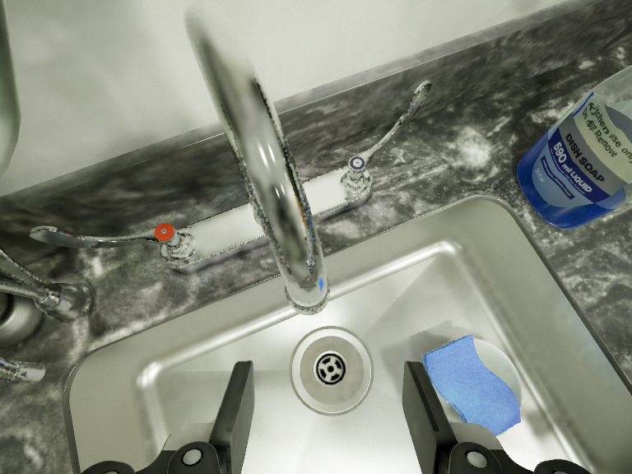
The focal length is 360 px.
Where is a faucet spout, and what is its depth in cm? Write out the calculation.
Pixel: (218, 55)
Endpoints: (237, 164), (288, 144)
Span in the image = sqrt((288 - 237)^2 + (164 - 144)^2) = 55 px
Physical span: about 1.8 cm
Distance from the camera = focal length * physical span / span in the image = 360 * 1.8 / 55 = 11.8 cm
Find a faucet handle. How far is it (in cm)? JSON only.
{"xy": [164, 233], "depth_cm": 34.2}
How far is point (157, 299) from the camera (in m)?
0.390
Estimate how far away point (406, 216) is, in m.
0.419
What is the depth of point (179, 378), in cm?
49.6
